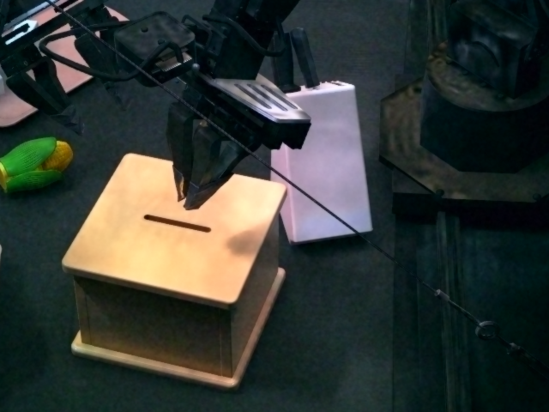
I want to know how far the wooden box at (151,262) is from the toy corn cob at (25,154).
0.3 m

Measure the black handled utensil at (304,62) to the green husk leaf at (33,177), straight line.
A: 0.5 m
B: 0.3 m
B

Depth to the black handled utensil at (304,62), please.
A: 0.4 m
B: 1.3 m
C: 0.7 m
B

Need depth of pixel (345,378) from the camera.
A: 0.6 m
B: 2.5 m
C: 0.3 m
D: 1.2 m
D

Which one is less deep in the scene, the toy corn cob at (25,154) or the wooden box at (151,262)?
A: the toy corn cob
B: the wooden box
B

